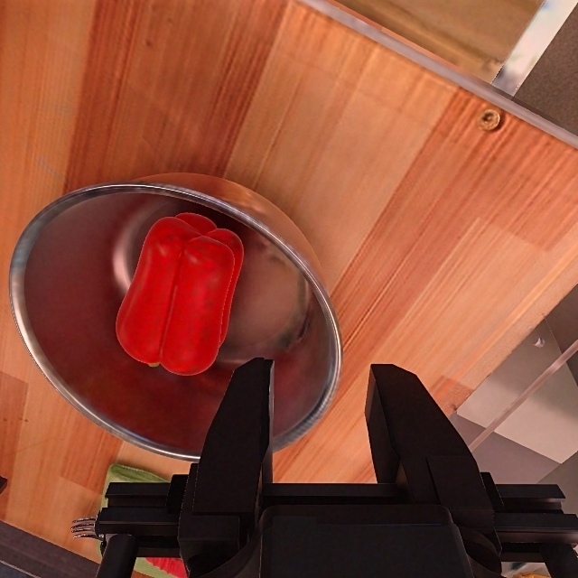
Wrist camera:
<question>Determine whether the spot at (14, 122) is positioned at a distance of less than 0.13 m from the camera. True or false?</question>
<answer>false</answer>
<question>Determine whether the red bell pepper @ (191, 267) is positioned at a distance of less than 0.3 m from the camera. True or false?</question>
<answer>true</answer>
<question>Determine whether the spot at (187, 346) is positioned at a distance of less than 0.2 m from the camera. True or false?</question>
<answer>true</answer>
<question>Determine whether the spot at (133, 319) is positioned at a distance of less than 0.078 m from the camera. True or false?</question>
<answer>false</answer>
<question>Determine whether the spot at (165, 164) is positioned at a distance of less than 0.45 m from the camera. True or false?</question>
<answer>true</answer>
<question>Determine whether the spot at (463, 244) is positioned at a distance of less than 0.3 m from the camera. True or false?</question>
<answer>true</answer>
